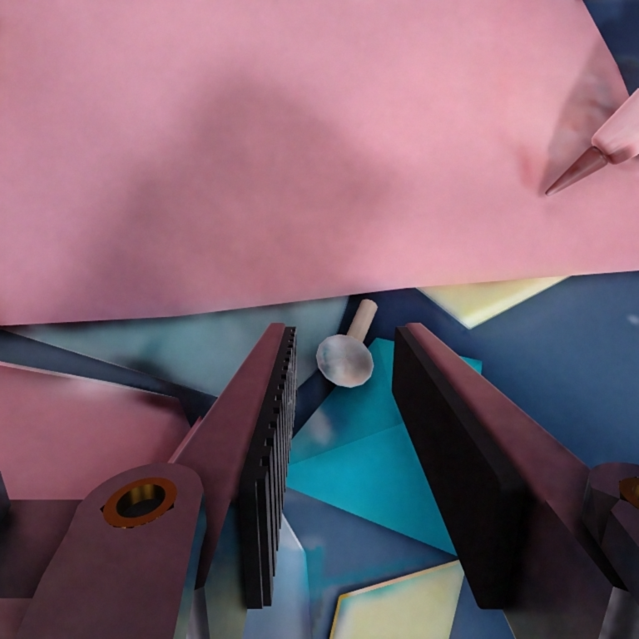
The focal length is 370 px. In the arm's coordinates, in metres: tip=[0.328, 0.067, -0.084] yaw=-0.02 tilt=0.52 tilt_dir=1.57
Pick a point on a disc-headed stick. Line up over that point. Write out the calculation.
Disc-headed stick: at (346, 356)
Spot straight below the gripper: (344, 363)
Gap right in the image ≈ 0.001 m
Gap up in the image ≈ 0.002 m
Image right, in the arm's axes = (cos(yaw), sin(yaw)) = (cos(-0.02), sin(-0.02)) = (1.000, -0.020)
Image up, in the arm's axes = (-sin(yaw), cos(yaw)) = (0.020, 1.000)
Move = gap right × image right + gap up × image up = 0.001 × (1.000, -0.020) + 0.002 × (0.020, 1.000) = (0.001, 0.002) m
New position = tip + move = (0.328, 0.067) + (0.001, 0.002) = (0.329, 0.069) m
Distance to move = √(0.001² + 0.002²) = 0.002 m
Already lined up (within 0.02 m)? 0.002 < 0.02, so yes
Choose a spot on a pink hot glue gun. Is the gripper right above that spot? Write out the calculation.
Pink hot glue gun: at (614, 136)
Spot straight below the gripper: (344, 363)
Gap right in the image ≈ 0.085 m
Gap up in the image ≈ 0.070 m
Image right, in the arm's axes = (cos(yaw), sin(yaw)) = (cos(-0.02), sin(-0.02)) = (1.000, -0.020)
Image up, in the arm's axes = (-sin(yaw), cos(yaw)) = (0.020, 1.000)
Move = gap right × image right + gap up × image up = 0.085 × (1.000, -0.020) + 0.070 × (0.020, 1.000) = (0.086, 0.068) m
New position = tip + move = (0.328, 0.067) + (0.086, 0.068) = (0.414, 0.135) m
Distance to move = √(0.086² + 0.068²) = 0.110 m
Lined up (within 0.02 m)? 0.110 ≥ 0.02, so no
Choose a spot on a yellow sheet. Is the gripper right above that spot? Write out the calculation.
Yellow sheet: at (473, 310)
Spot straight below the gripper: (344, 363)
Gap right in the image ≈ 0.046 m
Gap up in the image ≈ 0.020 m
Image right, in the arm's axes = (cos(yaw), sin(yaw)) = (cos(-0.02), sin(-0.02)) = (1.000, -0.020)
Image up, in the arm's axes = (-sin(yaw), cos(yaw)) = (0.020, 1.000)
Move = gap right × image right + gap up × image up = 0.046 × (1.000, -0.020) + 0.020 × (0.020, 1.000) = (0.046, 0.019) m
New position = tip + move = (0.328, 0.067) + (0.046, 0.019) = (0.374, 0.086) m
Distance to move = √(0.046² + 0.019²) = 0.050 m
Lined up (within 0.02 m)? 0.050 ≥ 0.02, so no
